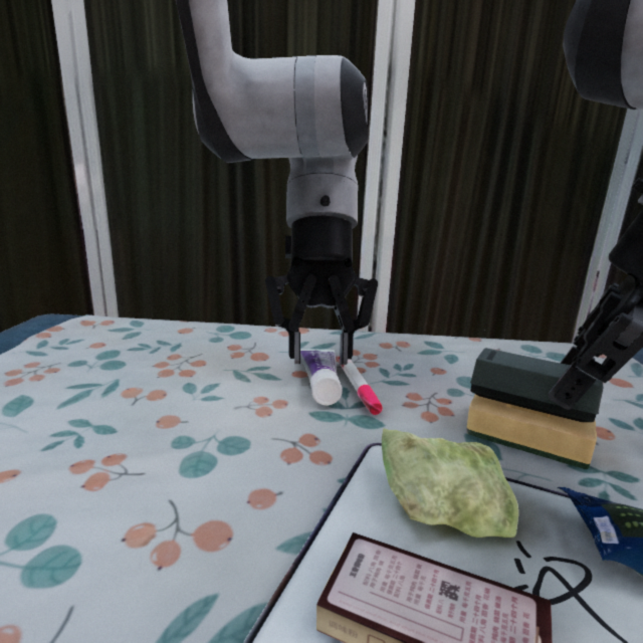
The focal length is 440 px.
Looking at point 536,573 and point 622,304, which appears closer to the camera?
point 536,573

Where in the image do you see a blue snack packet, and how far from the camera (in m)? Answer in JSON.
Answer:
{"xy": [612, 527], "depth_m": 0.289}

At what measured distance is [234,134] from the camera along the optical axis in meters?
0.45

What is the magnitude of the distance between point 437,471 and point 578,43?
0.981 feet

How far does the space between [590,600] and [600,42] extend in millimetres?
338

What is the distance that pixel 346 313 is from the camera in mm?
528

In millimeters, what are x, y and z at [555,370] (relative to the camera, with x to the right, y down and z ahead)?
(220, 46, 418)

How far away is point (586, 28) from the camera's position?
0.27 metres

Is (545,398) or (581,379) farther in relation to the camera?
(545,398)

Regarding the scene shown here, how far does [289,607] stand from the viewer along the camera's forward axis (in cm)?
25.8

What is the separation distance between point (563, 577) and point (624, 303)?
0.21 m

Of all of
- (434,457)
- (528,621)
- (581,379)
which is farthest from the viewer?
(581,379)

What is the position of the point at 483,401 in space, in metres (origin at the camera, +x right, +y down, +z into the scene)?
(0.164, 0.081, 0.450)

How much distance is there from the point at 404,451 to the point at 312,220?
0.28 m

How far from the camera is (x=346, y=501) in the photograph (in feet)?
1.12

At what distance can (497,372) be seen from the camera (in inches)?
16.80

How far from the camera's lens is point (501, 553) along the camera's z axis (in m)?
0.30

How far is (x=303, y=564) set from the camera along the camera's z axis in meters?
0.29
